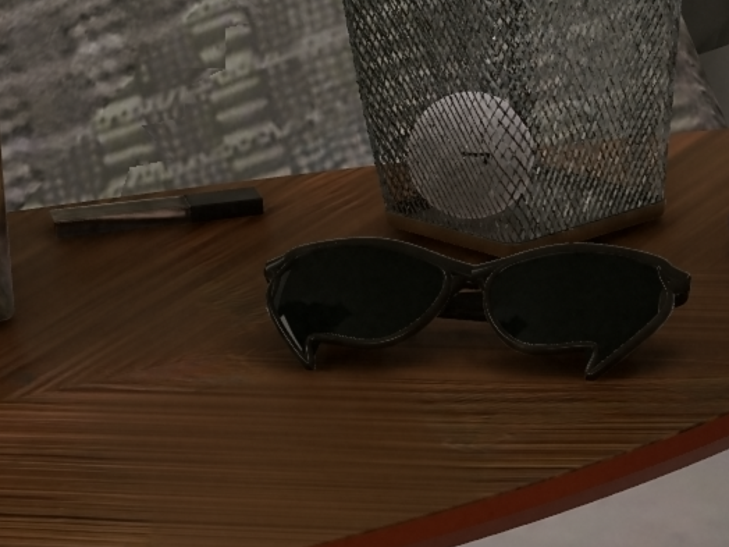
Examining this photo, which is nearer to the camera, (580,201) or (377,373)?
(377,373)

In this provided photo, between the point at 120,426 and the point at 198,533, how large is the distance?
0.106 m

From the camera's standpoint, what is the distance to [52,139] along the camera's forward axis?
2.824m

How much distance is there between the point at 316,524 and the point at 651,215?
300mm

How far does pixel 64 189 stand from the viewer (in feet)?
9.227

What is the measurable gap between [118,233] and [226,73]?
980 millimetres

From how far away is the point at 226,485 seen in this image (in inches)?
61.89

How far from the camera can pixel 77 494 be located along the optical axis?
5.159 feet

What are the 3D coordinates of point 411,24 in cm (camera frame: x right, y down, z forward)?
(1.5, -8.1, 176.1)

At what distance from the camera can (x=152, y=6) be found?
2.836 metres

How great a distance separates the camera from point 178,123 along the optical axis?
2.806 meters

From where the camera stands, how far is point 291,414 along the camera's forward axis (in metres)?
1.632

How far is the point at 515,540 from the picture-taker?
7.368 feet

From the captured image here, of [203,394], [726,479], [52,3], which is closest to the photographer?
[203,394]

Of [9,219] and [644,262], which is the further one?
[9,219]

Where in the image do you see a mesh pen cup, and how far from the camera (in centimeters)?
(523,224), 176.2 centimeters

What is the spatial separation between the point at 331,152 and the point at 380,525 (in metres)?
1.264

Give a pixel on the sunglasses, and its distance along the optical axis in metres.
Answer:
(544, 286), 1.662 metres

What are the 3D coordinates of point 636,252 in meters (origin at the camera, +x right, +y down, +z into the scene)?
(0.084, -0.006, 1.664)
